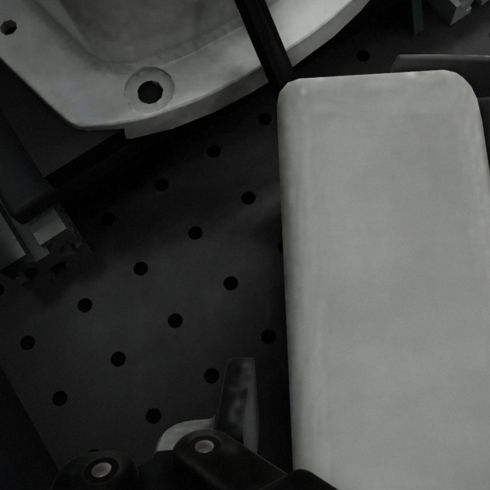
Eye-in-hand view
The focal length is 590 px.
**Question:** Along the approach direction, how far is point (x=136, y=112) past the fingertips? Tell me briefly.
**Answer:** 4.8 centimeters more.

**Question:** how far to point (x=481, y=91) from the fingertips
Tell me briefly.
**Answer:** Estimated at 9.4 centimeters.

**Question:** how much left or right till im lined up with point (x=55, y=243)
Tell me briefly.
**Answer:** For point (x=55, y=243): 11.7 centimeters left.

